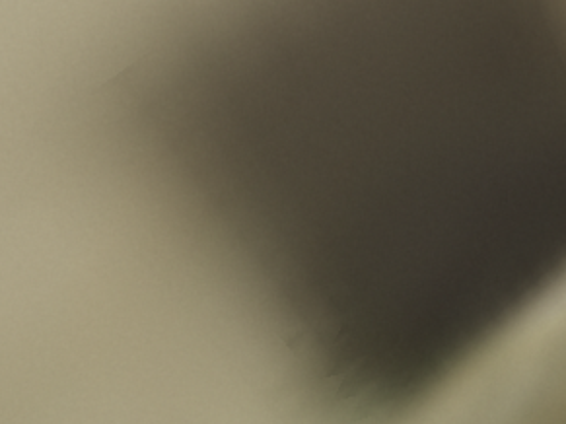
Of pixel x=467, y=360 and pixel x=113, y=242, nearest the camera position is pixel x=113, y=242.
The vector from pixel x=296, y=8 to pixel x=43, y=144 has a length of 26.7 cm.
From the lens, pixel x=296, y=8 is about 71.7 cm away.
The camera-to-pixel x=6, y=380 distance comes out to 75.7 cm.
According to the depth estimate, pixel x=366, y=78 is 77.0 cm from the camera.
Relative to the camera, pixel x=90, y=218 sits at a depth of 72.6 cm.
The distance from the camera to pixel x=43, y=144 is 68.7 cm.
